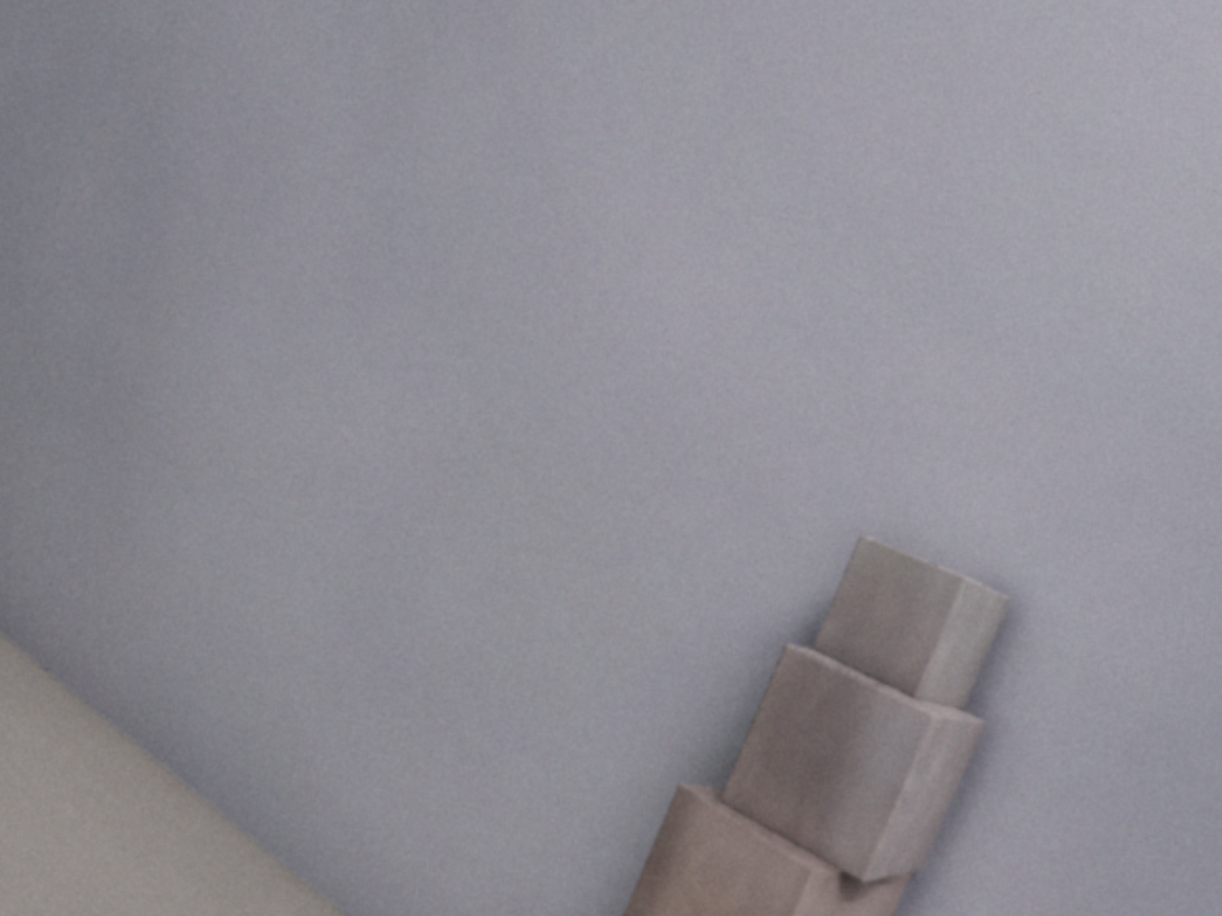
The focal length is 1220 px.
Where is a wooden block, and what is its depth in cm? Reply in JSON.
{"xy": [896, 779], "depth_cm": 34.0}
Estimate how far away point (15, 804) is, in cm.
47.9
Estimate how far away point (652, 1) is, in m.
0.505
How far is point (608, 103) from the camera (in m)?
0.507
